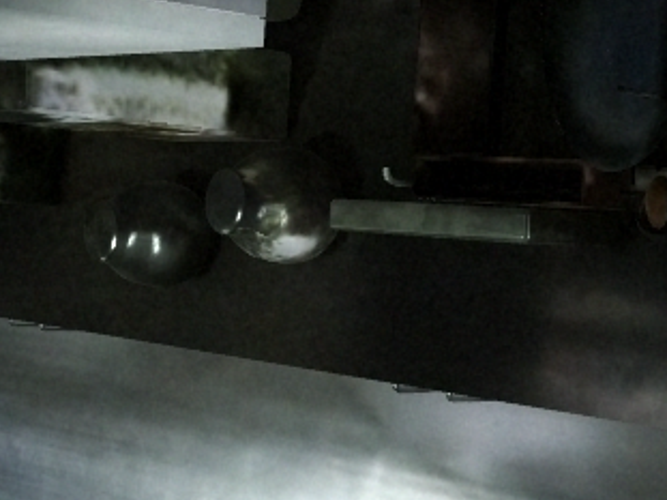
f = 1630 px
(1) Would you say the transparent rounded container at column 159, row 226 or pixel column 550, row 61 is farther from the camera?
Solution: transparent rounded container at column 159, row 226
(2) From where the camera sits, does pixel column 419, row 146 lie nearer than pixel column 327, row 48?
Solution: yep
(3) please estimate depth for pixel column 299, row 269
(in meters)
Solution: 1.80
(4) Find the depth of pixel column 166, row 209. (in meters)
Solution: 1.87
